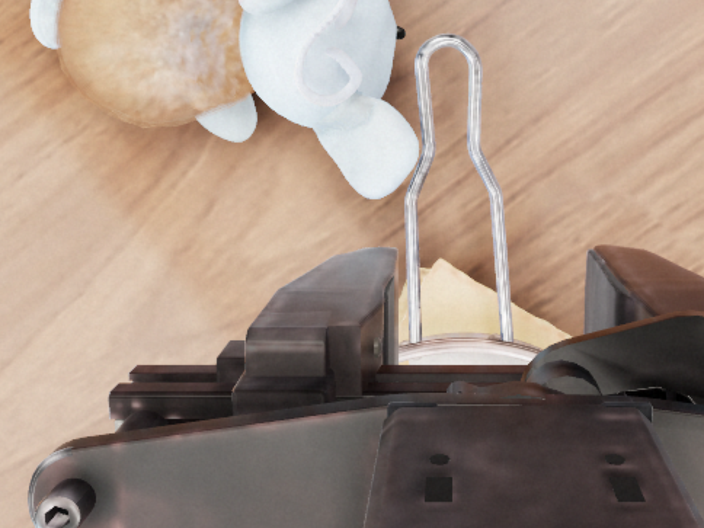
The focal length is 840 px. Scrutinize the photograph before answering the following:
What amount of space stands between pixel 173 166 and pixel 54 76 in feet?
0.12

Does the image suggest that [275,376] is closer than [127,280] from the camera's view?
Yes

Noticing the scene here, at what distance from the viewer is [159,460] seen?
93 mm

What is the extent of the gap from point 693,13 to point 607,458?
15.6 centimetres

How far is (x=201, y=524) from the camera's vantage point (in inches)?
3.72

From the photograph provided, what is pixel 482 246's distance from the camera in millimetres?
208

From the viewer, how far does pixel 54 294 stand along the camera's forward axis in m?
0.22

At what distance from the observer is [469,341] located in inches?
6.99

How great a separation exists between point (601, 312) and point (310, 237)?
97 millimetres

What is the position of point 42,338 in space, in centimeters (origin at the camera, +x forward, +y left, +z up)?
(22.2, 7.6, -1.8)

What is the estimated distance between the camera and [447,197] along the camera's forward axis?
0.21m

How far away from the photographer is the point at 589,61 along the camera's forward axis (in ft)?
0.65

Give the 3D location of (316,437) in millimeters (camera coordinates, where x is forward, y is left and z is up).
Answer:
(90, 3, -18)

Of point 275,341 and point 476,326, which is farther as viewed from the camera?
point 476,326

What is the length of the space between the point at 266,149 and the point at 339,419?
130 mm

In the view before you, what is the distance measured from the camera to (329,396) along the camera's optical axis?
103 mm
